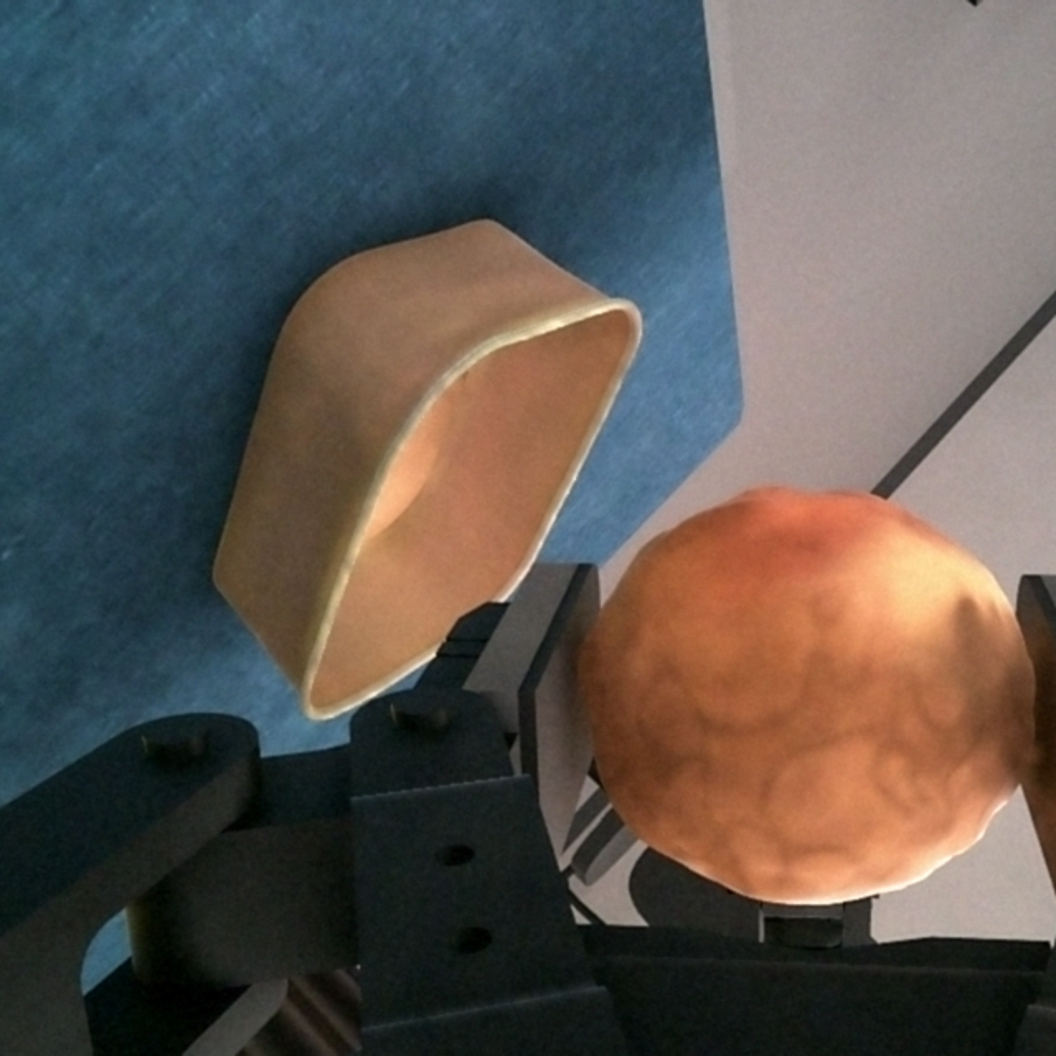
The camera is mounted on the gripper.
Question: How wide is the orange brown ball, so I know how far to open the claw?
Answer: about 4.4 cm

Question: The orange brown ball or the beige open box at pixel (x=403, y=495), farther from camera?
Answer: the beige open box

